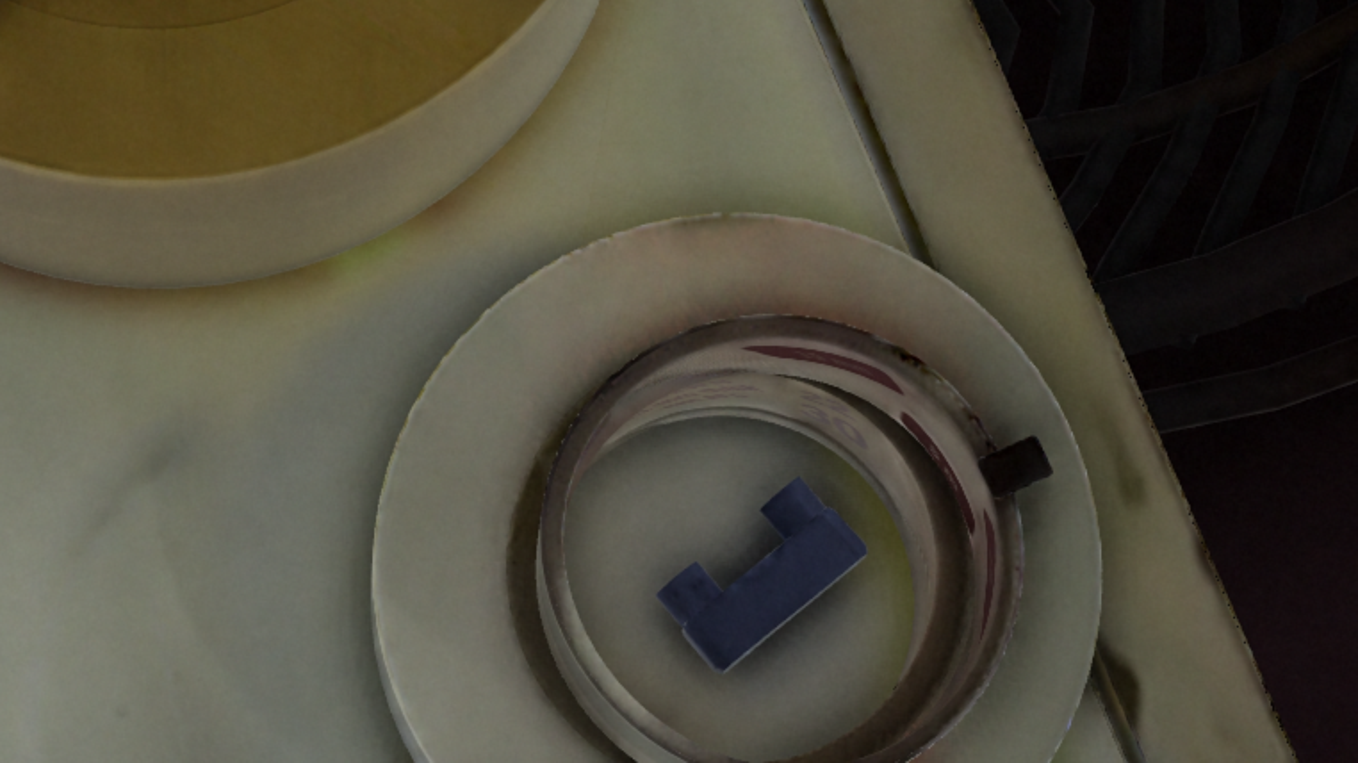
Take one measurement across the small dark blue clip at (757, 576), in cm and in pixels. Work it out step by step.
Physical span ~ 1.8 cm
Endpoints: (684, 637), (837, 512)
Apparent span = sqrt((837 - 684)**2 + (637 - 512)**2) = 198 px
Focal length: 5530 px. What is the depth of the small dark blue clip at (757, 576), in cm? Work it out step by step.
Distance = focal length * physical span / apparent span = 5530 * 1.8 / 198 = 50.3 cm
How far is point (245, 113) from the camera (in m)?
0.478
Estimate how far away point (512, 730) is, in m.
0.492
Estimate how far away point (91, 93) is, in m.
0.478
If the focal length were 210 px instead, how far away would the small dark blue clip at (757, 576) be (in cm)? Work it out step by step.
Distance = focal length * physical span / apparent span = 210 * 1.8 / 198 = 1.9 cm
